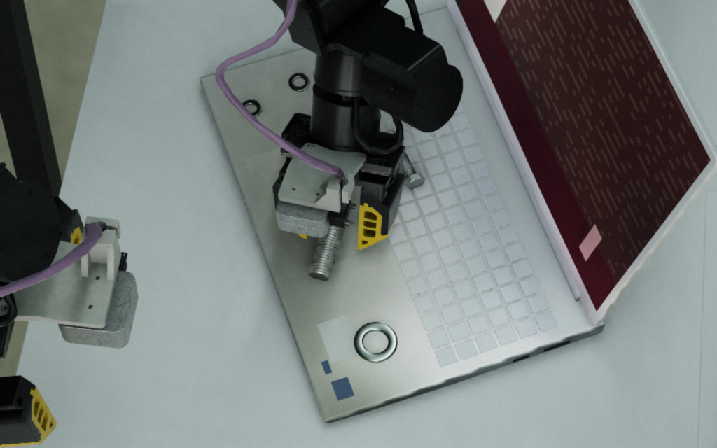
Input: How far off is the small steel bolt near column 418, row 178 from whoever took this picture? Use meters.
Output: 1.6m
Input: What's the length of the vector from the large steel washer near column 391, row 345 to the spot at pixel column 589, row 203? Use meters.
Output: 0.2m
Input: How far does the large steel washer near column 391, row 345 lie from the point of view of this shot? Use meters.
Output: 1.5m
